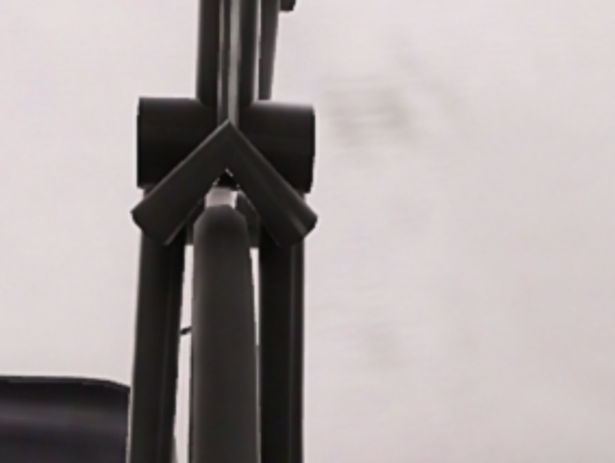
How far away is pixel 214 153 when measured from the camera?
0.094 meters

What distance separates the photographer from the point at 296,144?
9.8 centimetres

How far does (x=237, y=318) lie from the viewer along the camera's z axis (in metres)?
0.088

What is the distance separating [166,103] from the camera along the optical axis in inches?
3.91

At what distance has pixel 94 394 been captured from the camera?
155 mm

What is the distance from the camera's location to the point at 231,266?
92 millimetres

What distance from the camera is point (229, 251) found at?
94 mm

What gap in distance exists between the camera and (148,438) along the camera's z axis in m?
0.104

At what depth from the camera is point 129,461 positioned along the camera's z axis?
106mm
